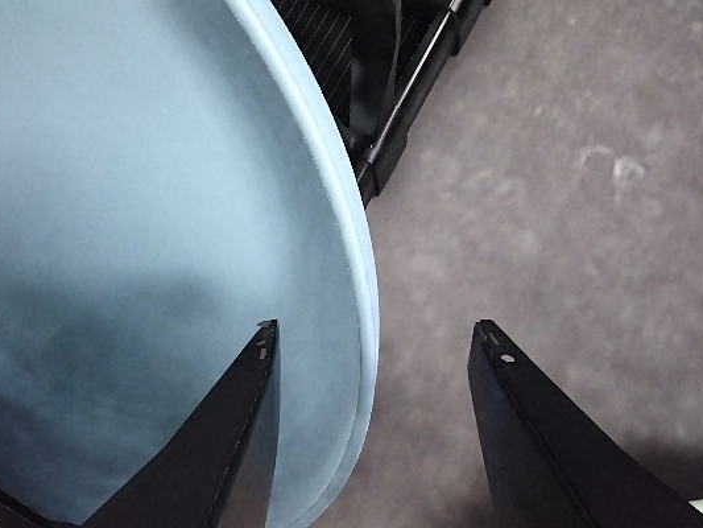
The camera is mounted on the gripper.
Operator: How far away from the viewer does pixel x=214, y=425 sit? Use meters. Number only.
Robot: 0.105
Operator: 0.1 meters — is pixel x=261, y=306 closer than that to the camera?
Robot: No.
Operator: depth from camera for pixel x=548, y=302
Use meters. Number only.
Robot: 0.254
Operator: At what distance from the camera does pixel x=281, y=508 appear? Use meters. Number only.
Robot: 0.182
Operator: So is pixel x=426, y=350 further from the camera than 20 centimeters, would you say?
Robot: Yes.
